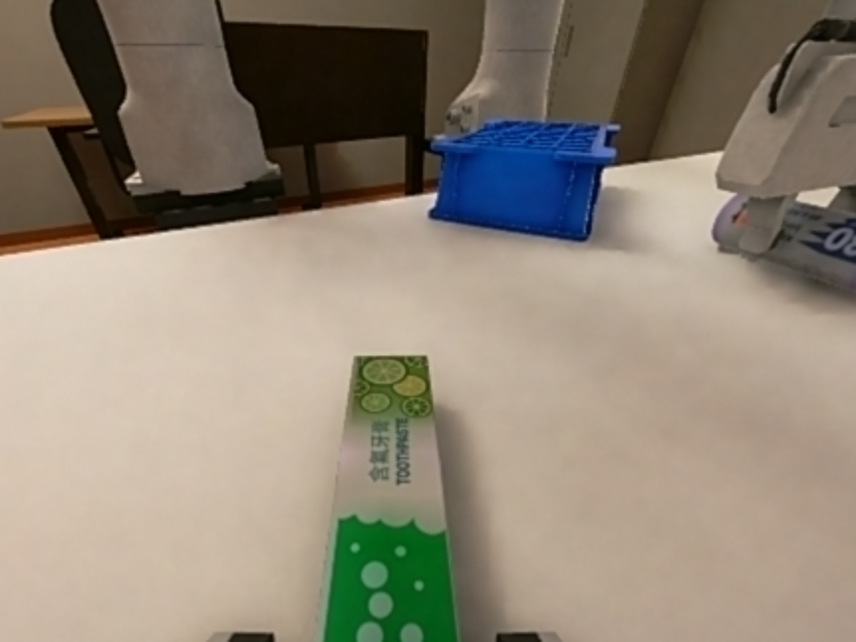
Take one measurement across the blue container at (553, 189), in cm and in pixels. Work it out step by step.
Physical span ~ 15.0 cm
Edge pixels: (441, 172), (601, 184)
Apparent span = sqrt((601 - 441)**2 + (184 - 172)**2) = 160 px
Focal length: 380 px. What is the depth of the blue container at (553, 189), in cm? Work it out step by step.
Depth = focal length * physical span / apparent span = 380 * 15.0 / 160 = 35.6 cm
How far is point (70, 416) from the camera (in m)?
0.180
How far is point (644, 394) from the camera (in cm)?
19.0
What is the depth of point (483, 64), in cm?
60.1
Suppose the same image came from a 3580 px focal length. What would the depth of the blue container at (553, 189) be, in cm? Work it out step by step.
Depth = focal length * physical span / apparent span = 3580 * 15.0 / 160 = 335.6 cm
